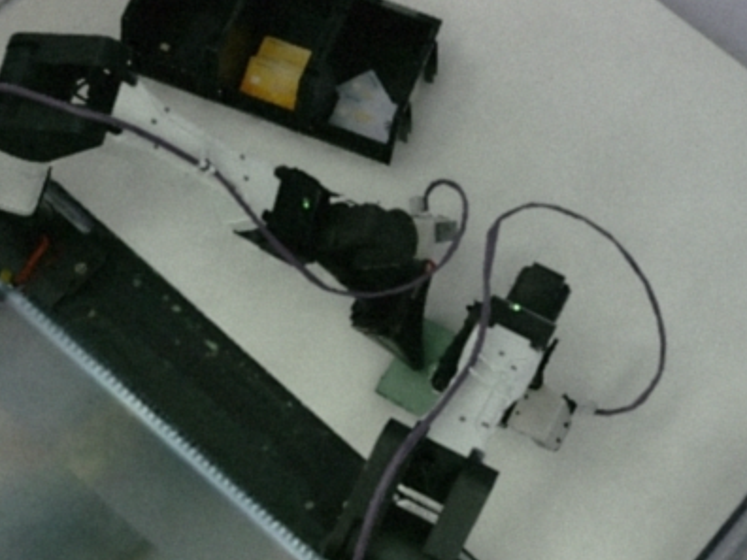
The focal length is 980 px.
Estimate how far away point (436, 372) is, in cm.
105.4
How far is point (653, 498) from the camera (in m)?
1.15
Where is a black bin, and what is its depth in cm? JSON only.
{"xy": [406, 51], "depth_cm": 126.9}
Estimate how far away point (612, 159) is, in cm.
124.5
